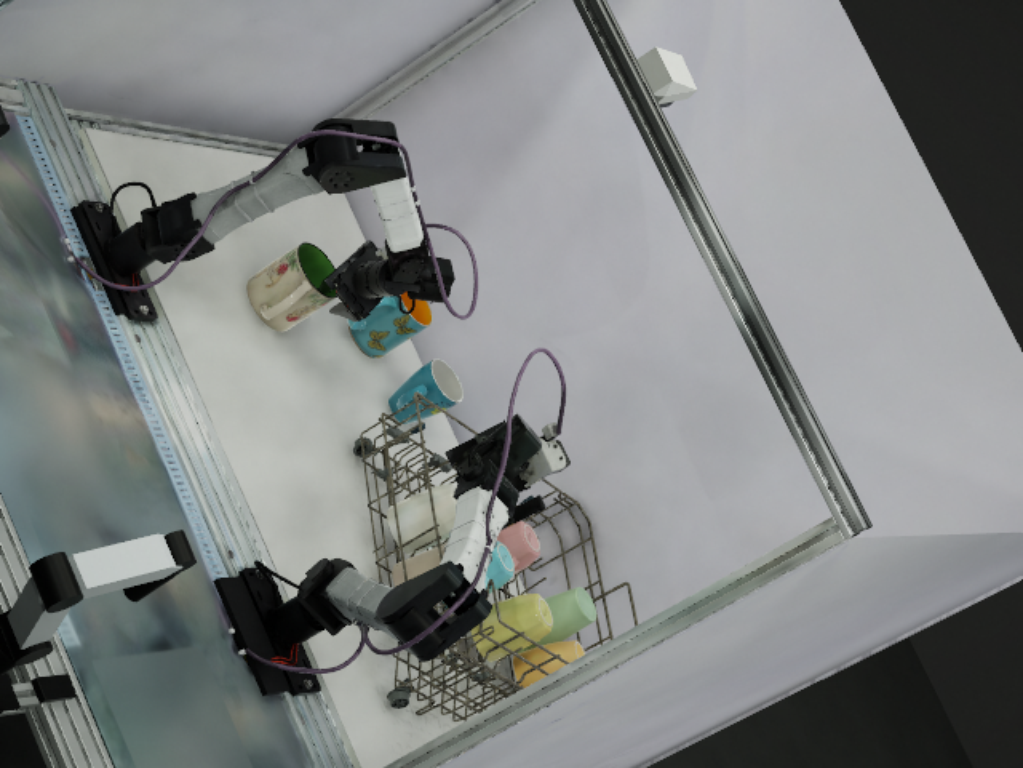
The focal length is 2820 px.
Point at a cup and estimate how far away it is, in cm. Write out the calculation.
Location: (298, 272)
Edges: (255, 312), (330, 262)
Apparent size = √((330 − 255)² + (312 − 262)²) = 90 px
Actual size ≈ 14.9 cm
Depth = focal length × actual size ÷ apparent size = 2820 × 14.9 ÷ 90 = 466.9 cm
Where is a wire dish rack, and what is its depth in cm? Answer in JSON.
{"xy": [402, 696], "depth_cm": 416.7}
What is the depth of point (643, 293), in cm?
464.7
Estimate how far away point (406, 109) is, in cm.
487.0
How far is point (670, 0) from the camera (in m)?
4.631
